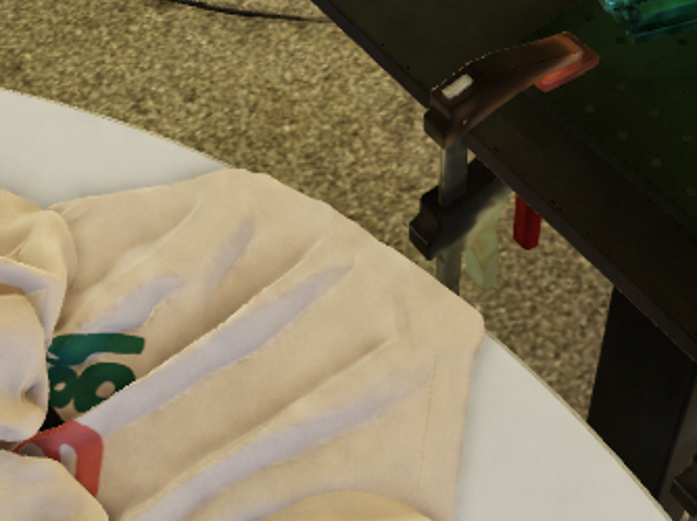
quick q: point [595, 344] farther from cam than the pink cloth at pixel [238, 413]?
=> Yes
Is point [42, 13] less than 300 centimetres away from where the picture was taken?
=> Yes
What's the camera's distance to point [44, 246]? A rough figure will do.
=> About 72 centimetres
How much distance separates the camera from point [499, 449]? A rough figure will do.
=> About 68 centimetres
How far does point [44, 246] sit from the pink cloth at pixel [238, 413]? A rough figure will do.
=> About 14 centimetres
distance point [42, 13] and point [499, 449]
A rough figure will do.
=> About 138 centimetres
